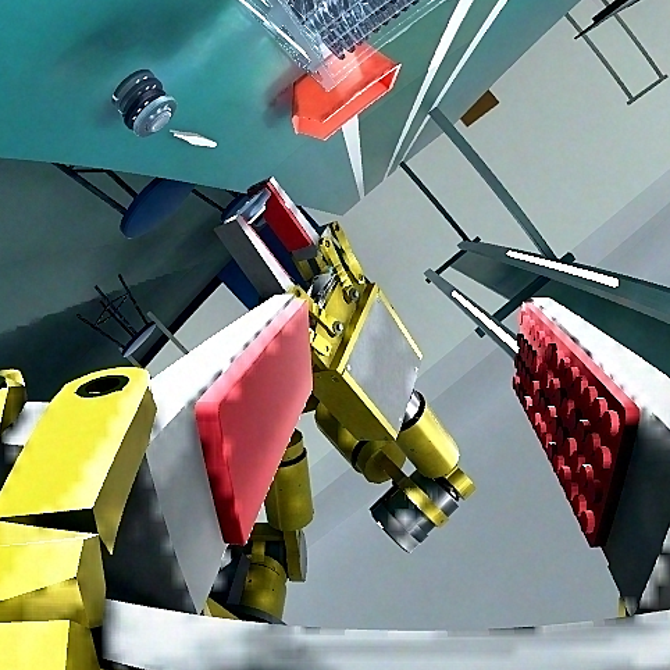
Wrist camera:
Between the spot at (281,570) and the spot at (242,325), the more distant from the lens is the spot at (281,570).
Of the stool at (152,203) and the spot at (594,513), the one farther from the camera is the stool at (152,203).
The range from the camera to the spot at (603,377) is 5.7 cm.
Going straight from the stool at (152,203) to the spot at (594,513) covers 150.6 cm.
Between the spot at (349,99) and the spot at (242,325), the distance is 53.4 cm.
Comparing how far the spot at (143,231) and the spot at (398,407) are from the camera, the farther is the spot at (143,231).
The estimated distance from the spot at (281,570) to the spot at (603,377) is 80.3 cm.
